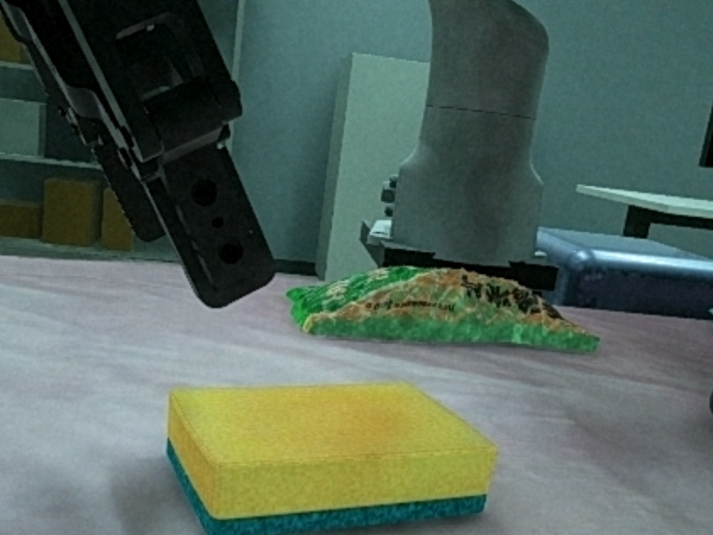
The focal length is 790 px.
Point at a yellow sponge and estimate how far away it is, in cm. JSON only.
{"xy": [305, 471], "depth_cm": 24.9}
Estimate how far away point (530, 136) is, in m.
0.76
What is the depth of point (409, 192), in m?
0.78
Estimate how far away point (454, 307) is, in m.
0.53
